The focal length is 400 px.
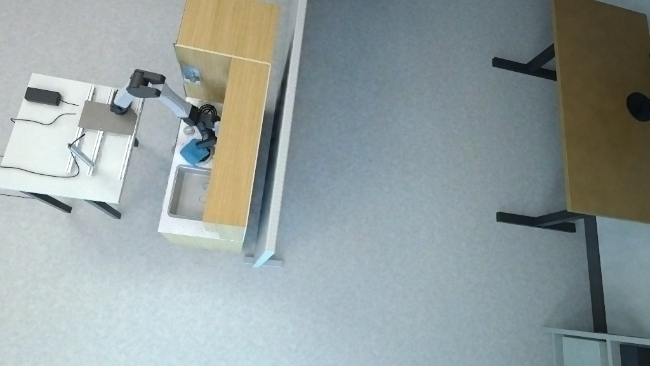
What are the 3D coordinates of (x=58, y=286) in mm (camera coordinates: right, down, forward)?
(-1476, 570, 2205)

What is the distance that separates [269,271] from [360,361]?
785mm

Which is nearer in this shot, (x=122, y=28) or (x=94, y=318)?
(x=94, y=318)

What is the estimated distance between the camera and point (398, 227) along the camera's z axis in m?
2.737

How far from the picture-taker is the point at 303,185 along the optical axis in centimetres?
266.6

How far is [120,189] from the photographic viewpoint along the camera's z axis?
5.799 ft

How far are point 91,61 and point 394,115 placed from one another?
2077 millimetres

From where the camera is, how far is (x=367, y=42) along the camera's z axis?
307.3cm

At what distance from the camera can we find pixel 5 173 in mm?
1683

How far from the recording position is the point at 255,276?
244.9 cm

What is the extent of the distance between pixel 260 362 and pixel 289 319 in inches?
11.31

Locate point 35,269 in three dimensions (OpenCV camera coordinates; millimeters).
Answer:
(-1600, 475, 2202)

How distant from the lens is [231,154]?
5.014 ft

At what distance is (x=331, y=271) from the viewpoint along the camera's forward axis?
2.560 meters

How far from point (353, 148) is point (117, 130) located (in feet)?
4.998

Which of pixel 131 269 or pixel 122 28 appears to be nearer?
pixel 131 269

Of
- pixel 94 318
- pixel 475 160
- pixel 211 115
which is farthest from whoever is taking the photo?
pixel 475 160
